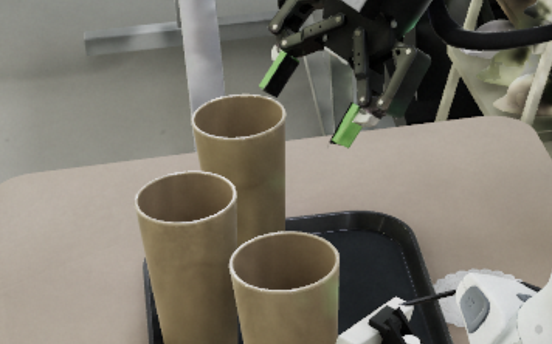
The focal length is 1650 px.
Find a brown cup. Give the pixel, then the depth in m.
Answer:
(191, 200), 1.467 m

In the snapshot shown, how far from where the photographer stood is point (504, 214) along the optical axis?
5.468ft

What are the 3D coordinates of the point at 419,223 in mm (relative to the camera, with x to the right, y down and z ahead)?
(144, 52, 1663)

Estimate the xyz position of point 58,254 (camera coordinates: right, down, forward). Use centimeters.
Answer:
(-21.9, 8.4, 165.9)

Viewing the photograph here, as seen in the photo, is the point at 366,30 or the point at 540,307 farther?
the point at 366,30

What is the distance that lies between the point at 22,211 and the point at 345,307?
397mm

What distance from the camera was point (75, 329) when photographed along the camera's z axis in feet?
5.067

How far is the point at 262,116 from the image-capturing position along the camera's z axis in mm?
1579

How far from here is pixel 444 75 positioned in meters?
3.332

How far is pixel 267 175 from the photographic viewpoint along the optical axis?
5.031ft

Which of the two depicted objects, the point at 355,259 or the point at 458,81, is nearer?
the point at 355,259

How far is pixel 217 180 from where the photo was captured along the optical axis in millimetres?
1446

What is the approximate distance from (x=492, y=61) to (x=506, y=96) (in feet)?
0.358

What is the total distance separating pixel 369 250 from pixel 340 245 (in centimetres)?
3.1

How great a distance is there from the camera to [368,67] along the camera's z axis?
137.6 centimetres

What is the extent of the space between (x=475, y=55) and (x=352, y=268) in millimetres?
1535

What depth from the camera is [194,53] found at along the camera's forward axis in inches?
124.72

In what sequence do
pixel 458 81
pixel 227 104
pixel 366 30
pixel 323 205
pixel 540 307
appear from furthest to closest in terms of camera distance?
pixel 458 81
pixel 323 205
pixel 227 104
pixel 366 30
pixel 540 307
